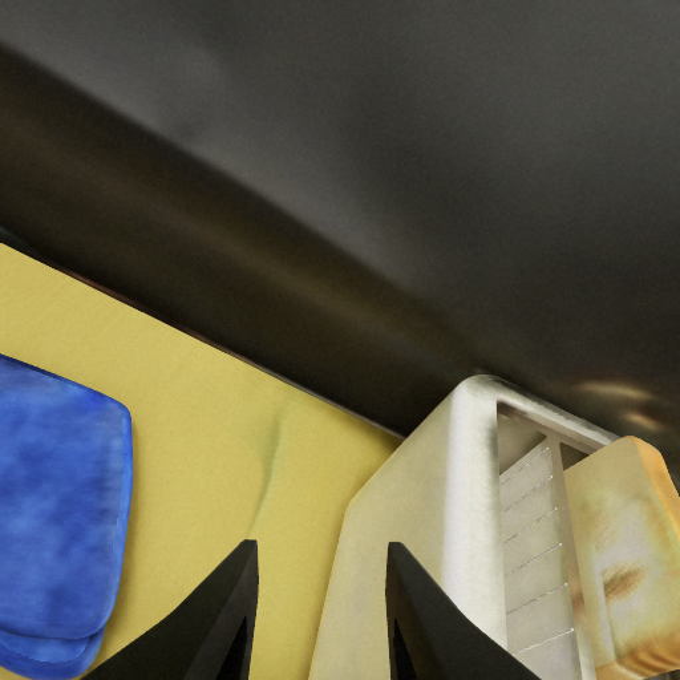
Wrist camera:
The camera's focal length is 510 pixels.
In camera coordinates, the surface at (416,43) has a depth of 0.22 m.
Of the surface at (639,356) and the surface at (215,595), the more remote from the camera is the surface at (639,356).
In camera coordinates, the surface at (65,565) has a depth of 0.26 m.
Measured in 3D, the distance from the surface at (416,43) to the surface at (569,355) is 0.16 m.
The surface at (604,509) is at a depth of 0.25 m.
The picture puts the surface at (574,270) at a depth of 0.23 m.
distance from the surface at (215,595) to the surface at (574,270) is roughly 0.20 m
